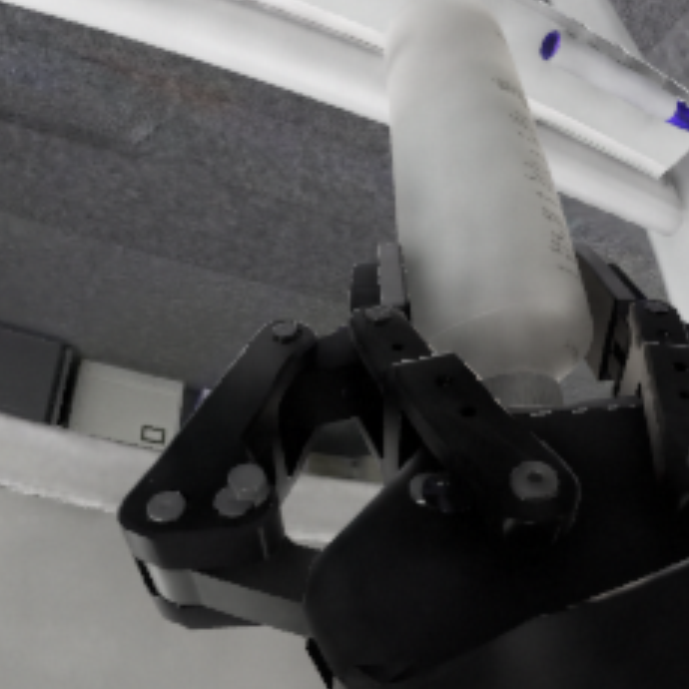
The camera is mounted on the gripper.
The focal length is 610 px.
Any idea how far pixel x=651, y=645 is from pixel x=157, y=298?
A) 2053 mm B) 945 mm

A)

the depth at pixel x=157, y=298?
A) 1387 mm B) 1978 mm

B)

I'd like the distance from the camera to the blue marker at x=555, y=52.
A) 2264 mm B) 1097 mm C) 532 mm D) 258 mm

D)

